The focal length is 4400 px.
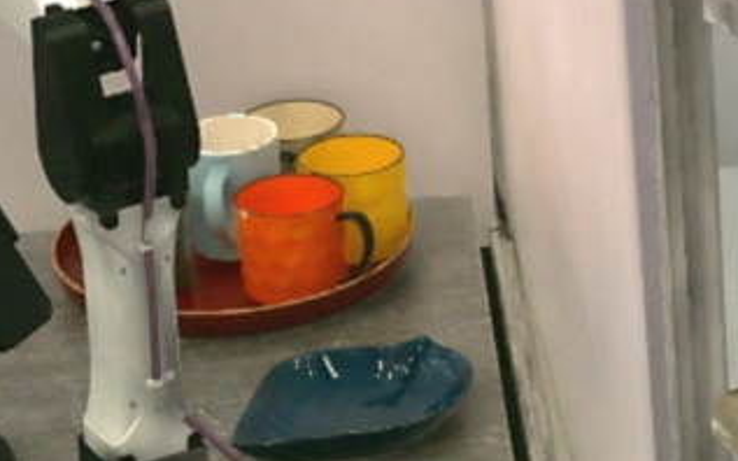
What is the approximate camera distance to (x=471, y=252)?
3634 millimetres

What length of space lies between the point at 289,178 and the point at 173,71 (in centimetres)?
70.0

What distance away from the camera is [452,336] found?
11.441ft

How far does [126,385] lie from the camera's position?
295.3 centimetres

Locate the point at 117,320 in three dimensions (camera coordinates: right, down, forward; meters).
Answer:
(-0.167, 0.060, 2.931)

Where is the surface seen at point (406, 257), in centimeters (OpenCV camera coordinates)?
(3.0, 2.2, 358.4)

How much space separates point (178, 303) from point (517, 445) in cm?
31.6

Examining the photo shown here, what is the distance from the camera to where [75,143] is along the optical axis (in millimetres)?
2854

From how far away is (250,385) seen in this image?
3.434m

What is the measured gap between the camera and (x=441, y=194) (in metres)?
3.780

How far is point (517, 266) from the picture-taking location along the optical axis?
12.134 ft

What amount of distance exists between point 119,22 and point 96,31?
0.032 m

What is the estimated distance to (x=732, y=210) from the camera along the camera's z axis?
12.028 ft
